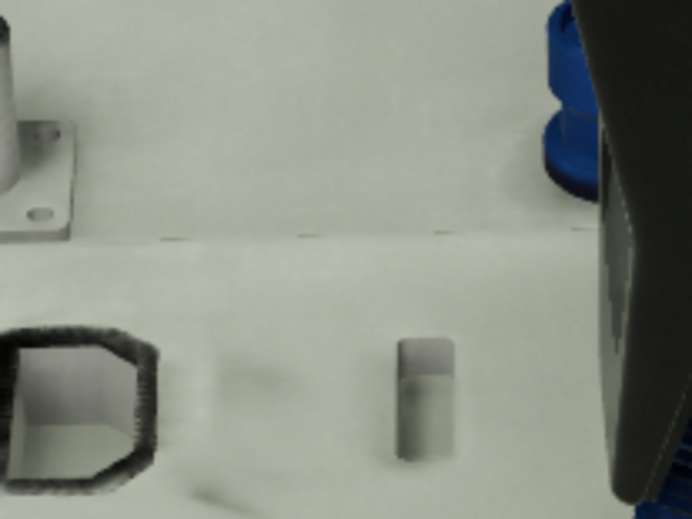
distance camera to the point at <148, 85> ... 59.6 cm
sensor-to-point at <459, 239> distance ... 55.9 cm
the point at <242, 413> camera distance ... 53.9 cm
